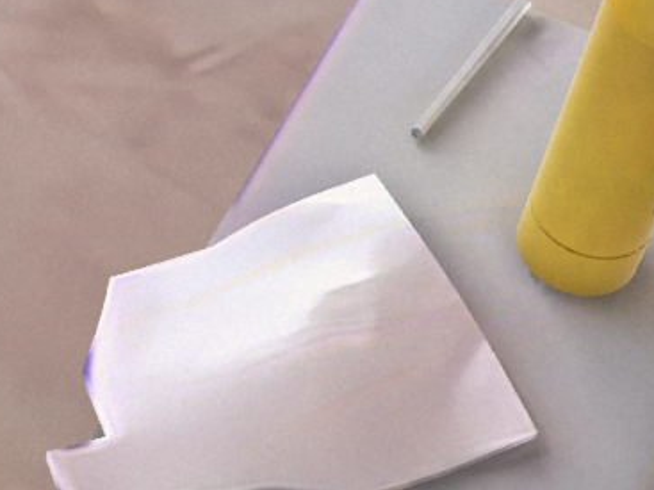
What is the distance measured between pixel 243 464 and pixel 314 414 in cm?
2.0

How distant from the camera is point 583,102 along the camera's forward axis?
1.484 feet

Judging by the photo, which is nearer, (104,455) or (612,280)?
(104,455)

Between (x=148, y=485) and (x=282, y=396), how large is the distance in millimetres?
39

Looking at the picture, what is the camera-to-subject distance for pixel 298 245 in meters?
0.472

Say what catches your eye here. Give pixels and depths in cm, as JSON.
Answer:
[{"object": "capped yellow glue stick", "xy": [633, 159], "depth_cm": 45.3}, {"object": "thin white rod", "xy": [510, 22], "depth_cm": 53.9}]

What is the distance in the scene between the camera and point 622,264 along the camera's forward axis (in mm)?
481

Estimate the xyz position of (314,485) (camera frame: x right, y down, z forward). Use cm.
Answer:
(-0.3, 4.9, 43.0)

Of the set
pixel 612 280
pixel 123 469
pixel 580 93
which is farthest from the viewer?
pixel 612 280

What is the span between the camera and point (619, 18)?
1.421 feet

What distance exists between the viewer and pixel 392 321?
0.460m

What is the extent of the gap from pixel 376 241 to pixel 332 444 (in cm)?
5.7

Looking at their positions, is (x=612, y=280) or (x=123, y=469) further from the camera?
(x=612, y=280)

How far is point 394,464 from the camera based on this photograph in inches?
17.27

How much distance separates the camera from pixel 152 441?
1.412 ft

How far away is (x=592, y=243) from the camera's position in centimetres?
47.3

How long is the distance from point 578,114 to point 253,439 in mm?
99

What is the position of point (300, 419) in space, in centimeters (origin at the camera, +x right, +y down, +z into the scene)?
(-0.6, 3.6, 43.9)
